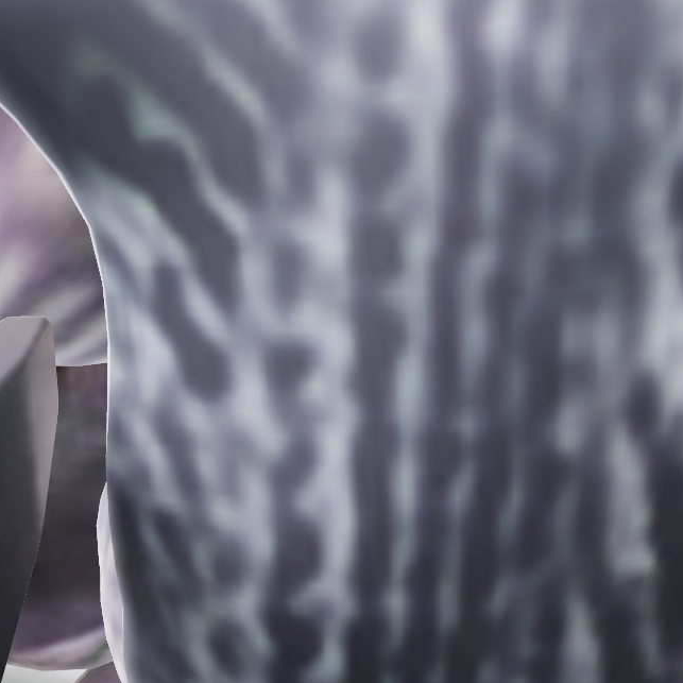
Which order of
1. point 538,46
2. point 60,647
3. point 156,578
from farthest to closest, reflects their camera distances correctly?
1. point 60,647
2. point 156,578
3. point 538,46

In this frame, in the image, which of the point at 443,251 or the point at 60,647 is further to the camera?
the point at 60,647

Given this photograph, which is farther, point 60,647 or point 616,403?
point 60,647

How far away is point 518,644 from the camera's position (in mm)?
97

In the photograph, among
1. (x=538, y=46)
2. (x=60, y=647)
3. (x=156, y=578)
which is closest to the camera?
(x=538, y=46)

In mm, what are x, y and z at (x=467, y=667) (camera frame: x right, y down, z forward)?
(10, 27, 97)

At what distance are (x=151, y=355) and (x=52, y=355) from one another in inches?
0.62

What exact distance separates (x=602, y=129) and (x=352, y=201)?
0.02 m

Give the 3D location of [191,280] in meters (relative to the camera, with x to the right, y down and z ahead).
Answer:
(-0.012, -0.005, 0.093)

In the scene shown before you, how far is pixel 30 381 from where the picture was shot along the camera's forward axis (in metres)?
0.10

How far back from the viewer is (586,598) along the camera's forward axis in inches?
3.76

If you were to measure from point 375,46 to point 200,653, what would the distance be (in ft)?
0.18

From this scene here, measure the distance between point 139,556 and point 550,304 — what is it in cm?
4.4

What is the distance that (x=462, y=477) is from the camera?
8.9cm

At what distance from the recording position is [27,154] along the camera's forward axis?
0.14 m

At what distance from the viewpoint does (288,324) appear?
8.9 cm

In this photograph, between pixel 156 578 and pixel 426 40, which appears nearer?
pixel 426 40

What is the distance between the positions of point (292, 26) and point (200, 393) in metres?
0.03

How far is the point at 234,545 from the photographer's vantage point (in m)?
0.10

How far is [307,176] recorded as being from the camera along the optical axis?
8.5 centimetres

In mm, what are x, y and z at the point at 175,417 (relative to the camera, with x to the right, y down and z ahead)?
(-14, 6, 97)

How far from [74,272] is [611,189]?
83mm

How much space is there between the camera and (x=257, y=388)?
9.2 cm
